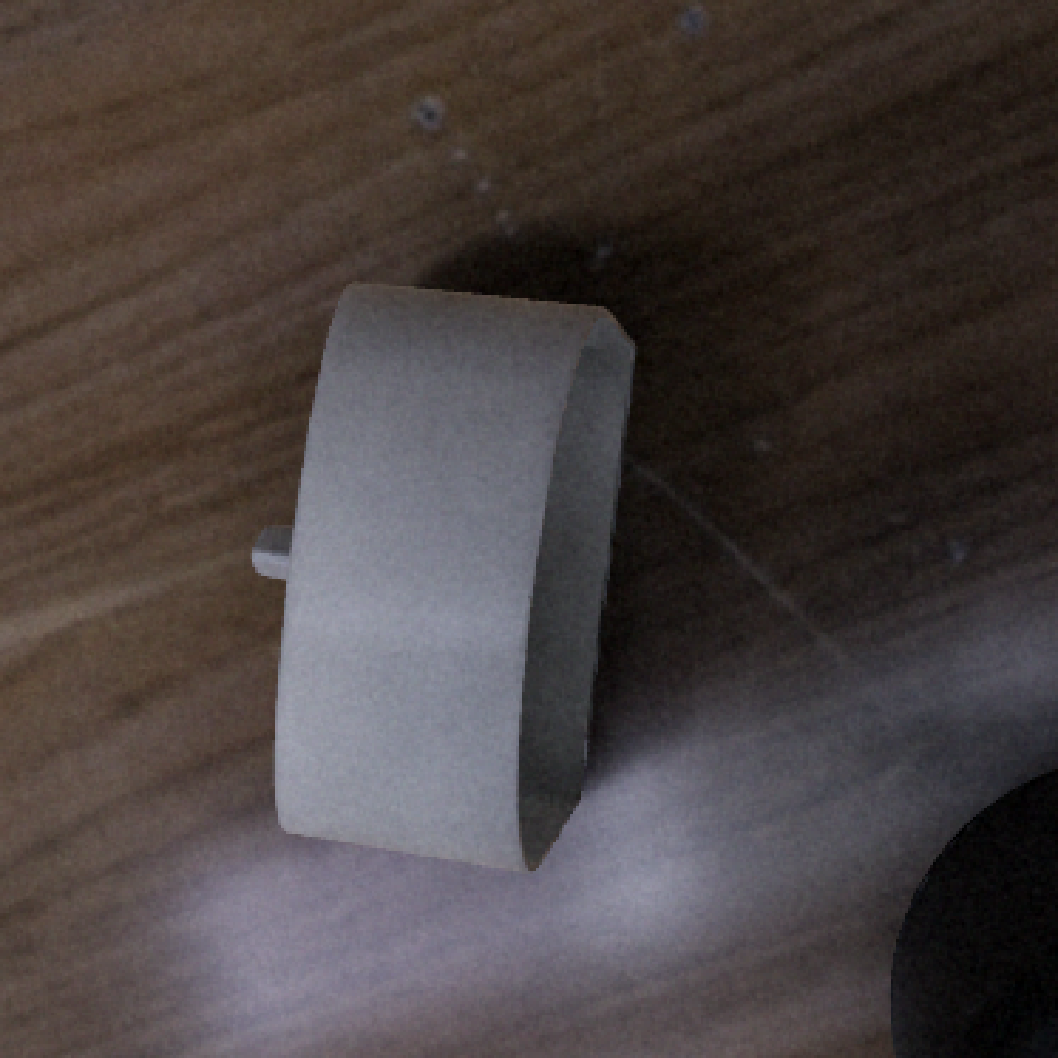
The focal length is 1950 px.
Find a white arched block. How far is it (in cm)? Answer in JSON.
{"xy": [480, 421], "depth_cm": 24.3}
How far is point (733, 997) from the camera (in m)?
0.316
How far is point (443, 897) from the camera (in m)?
0.327
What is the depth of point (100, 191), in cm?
33.9
